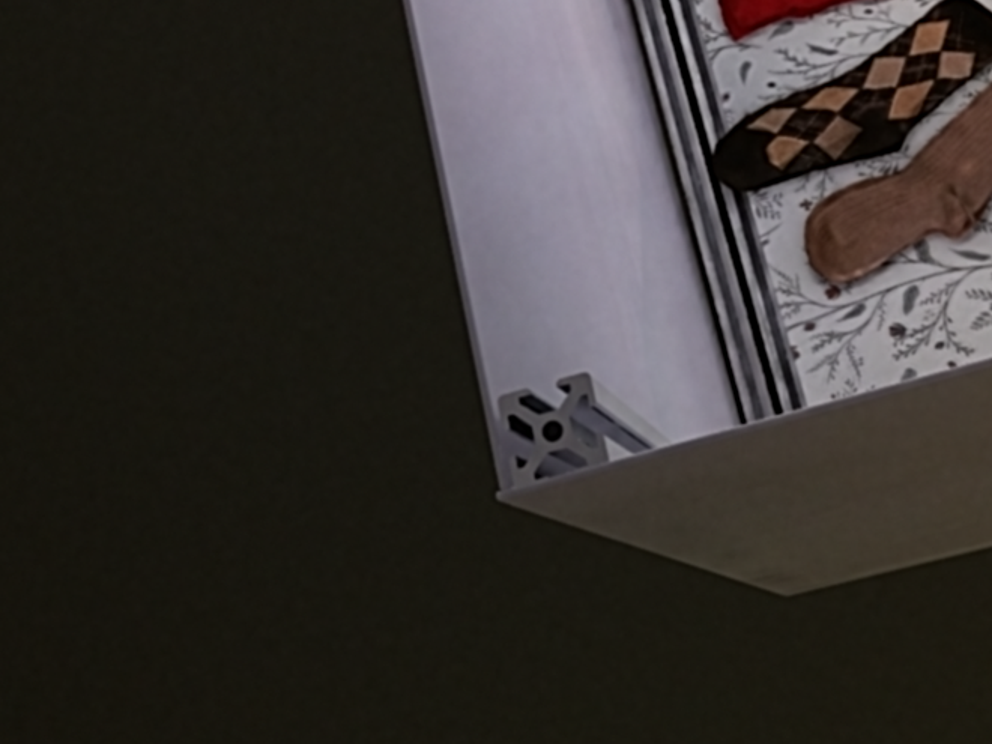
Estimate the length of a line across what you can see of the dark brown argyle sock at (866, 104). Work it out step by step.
Real size ≈ 9.9 cm
Endpoints: (847, 72), (894, 151)
Size in pixels = √((894 − 847)² + (151 − 72)²) = 92 px
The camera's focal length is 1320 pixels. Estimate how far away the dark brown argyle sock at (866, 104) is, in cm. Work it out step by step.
Distance = focal length × real size / size in pixels = 1320 × 9.9 / 92 = 142.0 cm
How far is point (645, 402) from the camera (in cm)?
74.0
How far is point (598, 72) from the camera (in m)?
1.003
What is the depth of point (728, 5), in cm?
142.7
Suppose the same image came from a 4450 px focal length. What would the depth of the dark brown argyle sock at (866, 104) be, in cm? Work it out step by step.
Distance = focal length × real size / size in pixels = 4450 × 9.9 / 92 = 478.9 cm
